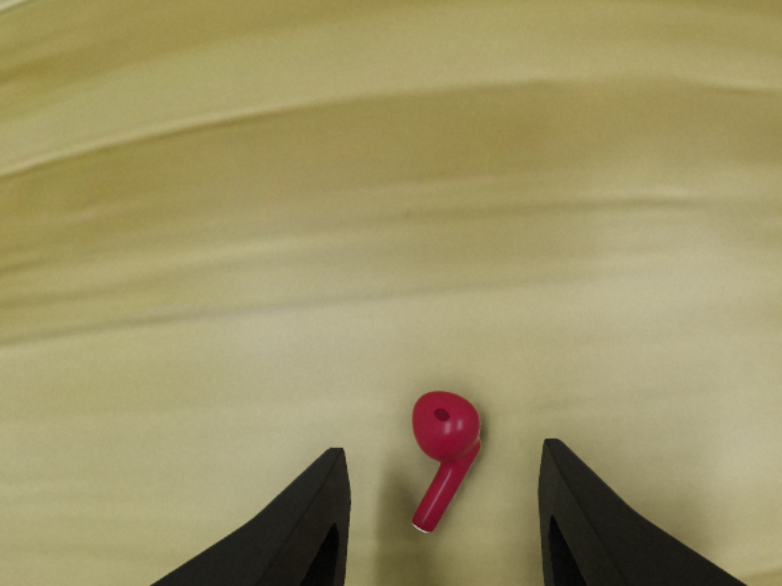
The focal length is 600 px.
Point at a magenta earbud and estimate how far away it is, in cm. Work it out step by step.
Position in the image: (440, 417)
Edges: (445, 510), (447, 392)
Size in the image = √((447 - 445)² + (510 - 392)²) = 118 px
True size ≈ 2.8 cm
Depth = focal length · true size / size in the image = 600 · 2.8 / 118 = 14.2 cm
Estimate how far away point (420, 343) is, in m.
0.15
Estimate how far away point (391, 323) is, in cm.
14.7
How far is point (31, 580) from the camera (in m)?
0.14
